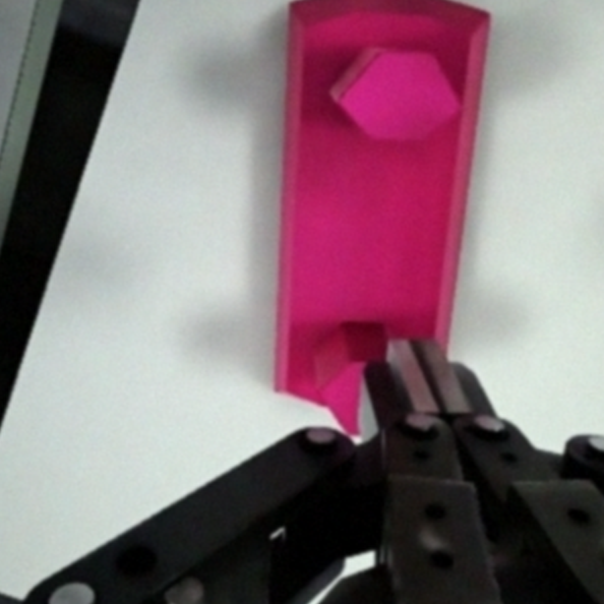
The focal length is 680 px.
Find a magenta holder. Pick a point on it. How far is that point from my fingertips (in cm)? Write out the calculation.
Where the fingertips would meet: at (408, 374), depth ≈ 16.9 cm
Magenta holder: at (387, 131), depth ≈ 18.8 cm
Forward = object depth − fingertip depth = 18.8 − 16.9 = 1.9 cm
Right of the fingertips ≈ -0.3 cm
Down from the fingertips ≈ -6.4 cm
Total distance = √(forward² + right² + down²) = √(1.9² + (-0.3)² + (-6.4)²) = 6.7 cm
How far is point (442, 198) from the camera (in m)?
0.228
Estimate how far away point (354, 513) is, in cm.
11.5
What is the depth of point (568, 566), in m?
0.085
